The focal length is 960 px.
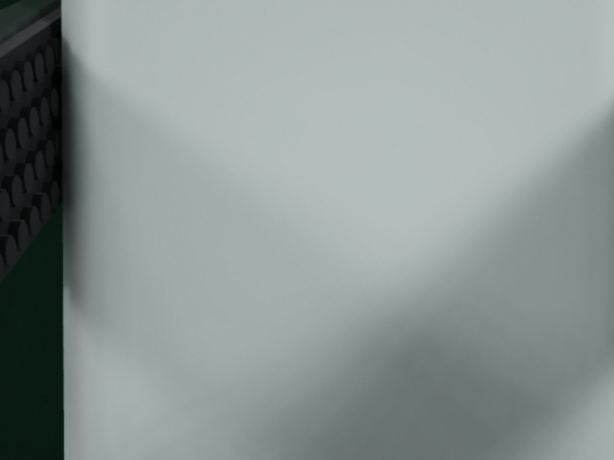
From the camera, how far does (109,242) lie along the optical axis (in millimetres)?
106

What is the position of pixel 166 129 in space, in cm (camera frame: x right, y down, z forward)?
(-1.5, -1.1, 10.5)

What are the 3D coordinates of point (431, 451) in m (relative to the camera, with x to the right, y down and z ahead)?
(0.014, 0.024, 0.105)

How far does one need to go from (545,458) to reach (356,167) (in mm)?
38

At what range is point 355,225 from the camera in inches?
4.13

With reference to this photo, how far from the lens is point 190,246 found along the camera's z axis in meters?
0.105

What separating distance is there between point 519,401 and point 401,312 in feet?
0.054

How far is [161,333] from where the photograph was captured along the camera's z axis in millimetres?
106

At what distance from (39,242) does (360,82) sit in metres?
0.100

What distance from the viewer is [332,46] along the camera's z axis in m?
0.104

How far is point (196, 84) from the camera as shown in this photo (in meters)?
0.105

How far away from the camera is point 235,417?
4.16 inches

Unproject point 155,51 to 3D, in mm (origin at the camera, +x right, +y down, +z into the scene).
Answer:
(-16, -19, 105)

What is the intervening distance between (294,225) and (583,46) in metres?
0.037

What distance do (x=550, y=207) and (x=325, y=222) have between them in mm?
25

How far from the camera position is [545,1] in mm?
103

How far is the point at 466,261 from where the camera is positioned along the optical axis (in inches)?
4.11
